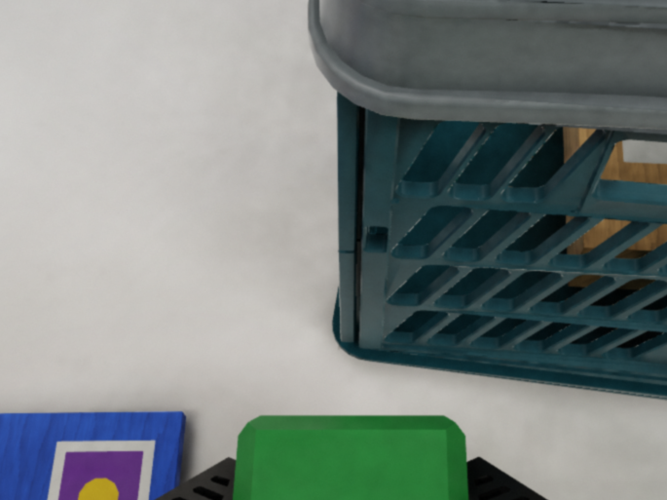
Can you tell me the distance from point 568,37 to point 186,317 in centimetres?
17.6

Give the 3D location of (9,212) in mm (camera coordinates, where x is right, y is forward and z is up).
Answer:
(-108, 292, 12)

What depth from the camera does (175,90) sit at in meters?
0.312

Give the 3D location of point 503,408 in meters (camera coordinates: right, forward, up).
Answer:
(0.051, 0.252, -0.047)

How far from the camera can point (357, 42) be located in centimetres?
13.7

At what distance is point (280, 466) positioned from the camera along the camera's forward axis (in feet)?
0.525

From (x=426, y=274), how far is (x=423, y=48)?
146mm

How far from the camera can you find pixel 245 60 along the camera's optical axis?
1.039 feet

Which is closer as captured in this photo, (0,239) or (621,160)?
(621,160)

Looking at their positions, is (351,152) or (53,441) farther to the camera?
(53,441)

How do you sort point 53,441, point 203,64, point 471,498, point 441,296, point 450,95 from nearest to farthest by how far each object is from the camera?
point 450,95
point 471,498
point 441,296
point 53,441
point 203,64

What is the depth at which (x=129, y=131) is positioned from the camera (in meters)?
0.305

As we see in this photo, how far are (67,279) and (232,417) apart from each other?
0.237 feet

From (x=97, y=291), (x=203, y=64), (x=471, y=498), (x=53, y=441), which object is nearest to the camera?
(x=471, y=498)

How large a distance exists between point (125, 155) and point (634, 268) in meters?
0.181

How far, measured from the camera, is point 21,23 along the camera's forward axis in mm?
330

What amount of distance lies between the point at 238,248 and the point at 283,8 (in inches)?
4.05

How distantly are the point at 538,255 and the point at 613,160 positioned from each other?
2.92 inches

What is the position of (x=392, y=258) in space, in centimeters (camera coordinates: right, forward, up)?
(1.4, 20.4, -0.2)

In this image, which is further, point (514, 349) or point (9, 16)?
point (9, 16)

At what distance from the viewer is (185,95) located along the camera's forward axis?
31.1 cm

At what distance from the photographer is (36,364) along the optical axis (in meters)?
0.267

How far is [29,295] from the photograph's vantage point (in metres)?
0.278
